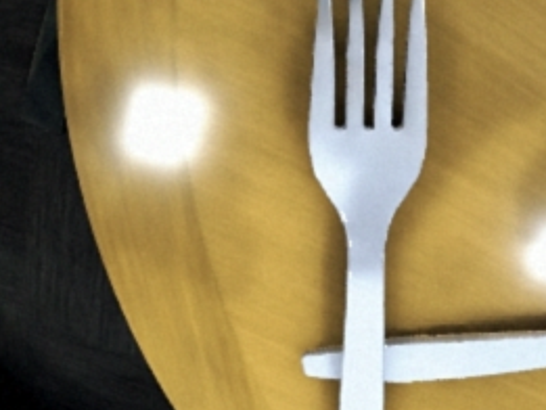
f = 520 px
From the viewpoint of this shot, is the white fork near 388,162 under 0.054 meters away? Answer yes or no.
no
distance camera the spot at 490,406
0.140 meters
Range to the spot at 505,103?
0.108 meters
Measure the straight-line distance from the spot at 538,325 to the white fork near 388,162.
0.065 meters
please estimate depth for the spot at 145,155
0.124 meters
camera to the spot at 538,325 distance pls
0.128 meters
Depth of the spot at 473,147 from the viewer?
0.113 meters
